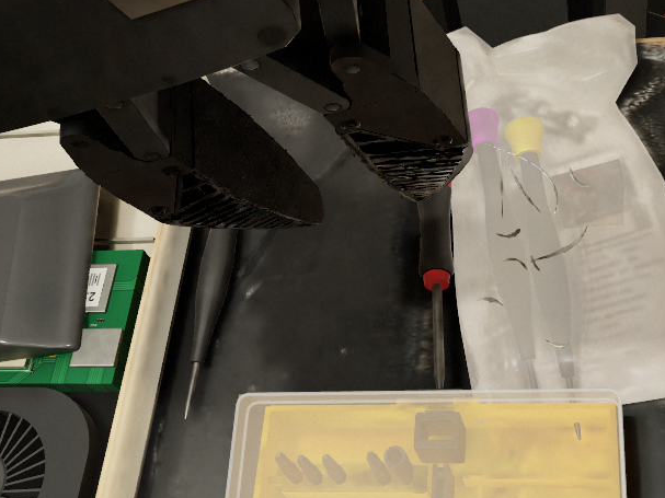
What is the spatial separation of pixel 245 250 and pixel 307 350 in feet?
0.165

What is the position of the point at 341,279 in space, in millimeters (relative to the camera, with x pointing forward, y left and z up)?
(351, -3, -11)

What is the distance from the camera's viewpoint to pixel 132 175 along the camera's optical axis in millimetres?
239

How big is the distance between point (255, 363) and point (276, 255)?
4.3 cm

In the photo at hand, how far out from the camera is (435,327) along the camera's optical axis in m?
0.322

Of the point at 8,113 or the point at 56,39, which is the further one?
the point at 8,113

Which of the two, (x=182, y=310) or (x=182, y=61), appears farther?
(x=182, y=310)

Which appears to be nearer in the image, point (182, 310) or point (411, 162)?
point (411, 162)

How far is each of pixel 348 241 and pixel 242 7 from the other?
8.26 inches

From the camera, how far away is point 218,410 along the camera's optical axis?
33.6 centimetres

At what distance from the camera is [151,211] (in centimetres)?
25.9

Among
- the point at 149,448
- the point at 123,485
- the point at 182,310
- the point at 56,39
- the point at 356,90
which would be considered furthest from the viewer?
the point at 182,310

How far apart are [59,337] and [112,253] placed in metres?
0.037

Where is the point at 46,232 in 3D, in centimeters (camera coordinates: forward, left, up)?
(35.2, 10.0, 0.6)

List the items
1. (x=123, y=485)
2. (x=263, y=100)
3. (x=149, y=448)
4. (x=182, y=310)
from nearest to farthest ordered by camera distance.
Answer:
1. (x=123, y=485)
2. (x=149, y=448)
3. (x=182, y=310)
4. (x=263, y=100)

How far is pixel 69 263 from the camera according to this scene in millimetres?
347

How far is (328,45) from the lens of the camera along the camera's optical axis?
7.78 inches

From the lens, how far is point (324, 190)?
1.222 ft

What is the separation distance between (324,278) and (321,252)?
0.011 meters

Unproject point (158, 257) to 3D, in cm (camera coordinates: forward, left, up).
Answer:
(34.7, 6.0, -0.3)

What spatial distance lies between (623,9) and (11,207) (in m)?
0.543

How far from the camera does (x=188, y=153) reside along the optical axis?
23.8cm

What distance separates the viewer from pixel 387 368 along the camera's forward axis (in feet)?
1.079
